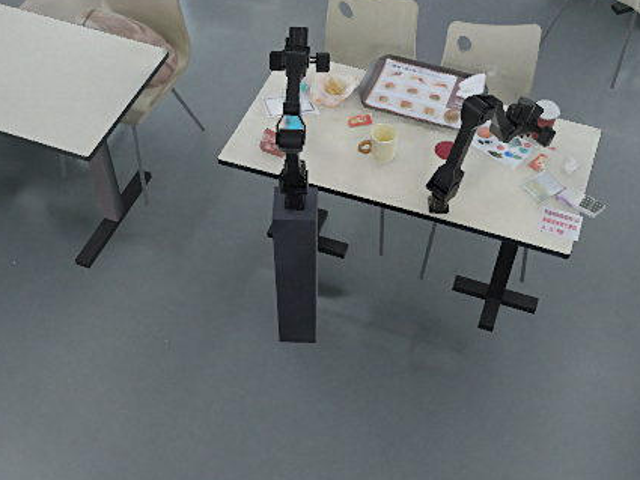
Work out how far the surface at (310, 187) is from the pale rectangular packet at (548, 187). -> 0.78 m
Work out how far the dark tray at (380, 62) is from the surface at (390, 98). -> 0.19 m
Work out how far the printed tray liner at (392, 94) is from the surface at (422, 80). -> 0.13 m
Work out how far the surface at (298, 44) is from the surface at (295, 238). -> 0.63 m
Work out how far the surface at (538, 136) is from the surface at (469, 33). -> 0.52 m
